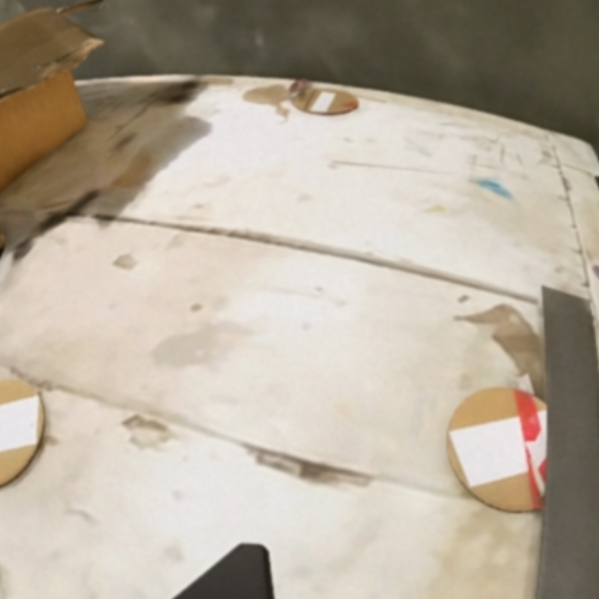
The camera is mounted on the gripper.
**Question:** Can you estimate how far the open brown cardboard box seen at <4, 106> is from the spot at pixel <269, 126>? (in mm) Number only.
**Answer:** 205

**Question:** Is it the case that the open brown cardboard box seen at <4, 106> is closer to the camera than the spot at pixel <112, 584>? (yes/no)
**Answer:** No

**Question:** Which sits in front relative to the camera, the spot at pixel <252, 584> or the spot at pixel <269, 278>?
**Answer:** spot at pixel <252, 584>

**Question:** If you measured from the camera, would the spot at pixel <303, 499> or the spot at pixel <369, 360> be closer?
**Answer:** spot at pixel <303, 499>

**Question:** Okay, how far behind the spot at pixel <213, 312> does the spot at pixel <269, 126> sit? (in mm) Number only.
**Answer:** 124

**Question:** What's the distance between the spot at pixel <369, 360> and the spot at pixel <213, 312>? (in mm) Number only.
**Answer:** 76

